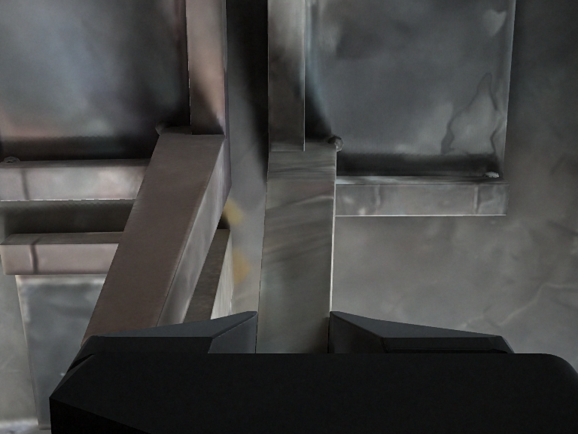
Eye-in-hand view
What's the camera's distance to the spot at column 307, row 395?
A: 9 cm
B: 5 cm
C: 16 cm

A: 9 cm

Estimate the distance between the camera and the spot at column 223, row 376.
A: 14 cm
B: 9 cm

B: 9 cm

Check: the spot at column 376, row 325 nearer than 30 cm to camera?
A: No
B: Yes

B: Yes

